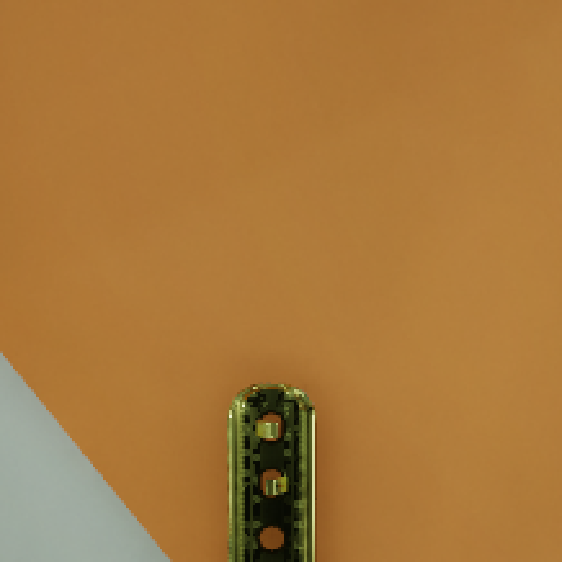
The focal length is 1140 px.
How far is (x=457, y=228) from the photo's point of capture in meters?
0.210

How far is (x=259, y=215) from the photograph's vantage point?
8.26 inches

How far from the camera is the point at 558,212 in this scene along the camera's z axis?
211 millimetres

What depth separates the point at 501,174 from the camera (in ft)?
0.689

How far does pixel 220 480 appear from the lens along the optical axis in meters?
0.212

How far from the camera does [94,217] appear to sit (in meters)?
0.209

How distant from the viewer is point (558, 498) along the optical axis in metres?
0.213

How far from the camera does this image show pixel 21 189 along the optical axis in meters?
0.209

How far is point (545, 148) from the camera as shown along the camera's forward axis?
210mm
